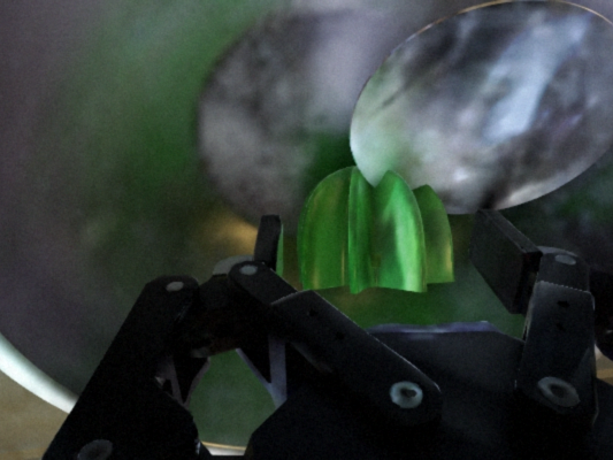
1. I need the actual distance from the spot at pixel <78, 420> to the spot at pixel <242, 62>, not the on-screen one.
Just about 116 millimetres.
2. I need the actual distance from the spot at pixel <354, 115> to the spot at pixel <21, 232>, not the on-screen one.
Just about 97 millimetres.
3. I need the actual distance from the spot at pixel <196, 2> to the spot at pixel <283, 144>, not the on-screen one.
Just about 58 millimetres.
4. Work out how far the spot at pixel <283, 144> is from the camera's viewpoint.
It's roughly 164 millimetres from the lens.
5. Can you tell if the spot at pixel <354, 115> is more than 300 millimetres away from the camera? Reply YES or NO.
NO
6. Could you figure out which of the spot at pixel <78, 420> and the spot at pixel <196, 2> is farther away?
That's the spot at pixel <196, 2>.
